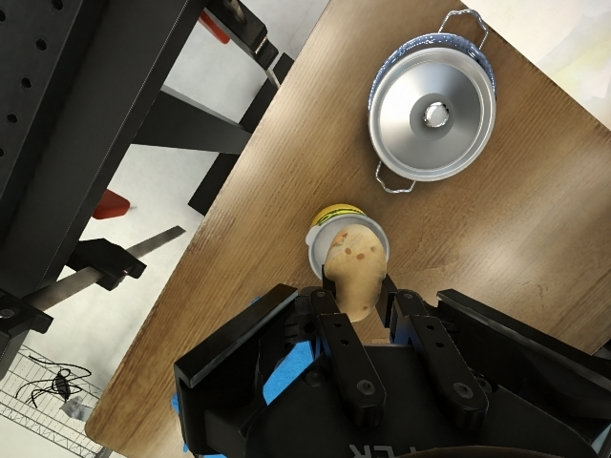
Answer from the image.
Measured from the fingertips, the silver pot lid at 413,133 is 0.13 m away.
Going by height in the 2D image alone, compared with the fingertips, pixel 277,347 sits lower.
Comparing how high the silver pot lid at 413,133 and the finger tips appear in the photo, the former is higher.
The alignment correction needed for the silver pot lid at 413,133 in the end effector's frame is 0.05 m to the right and 0.09 m up.
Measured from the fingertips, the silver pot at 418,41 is 0.18 m away.
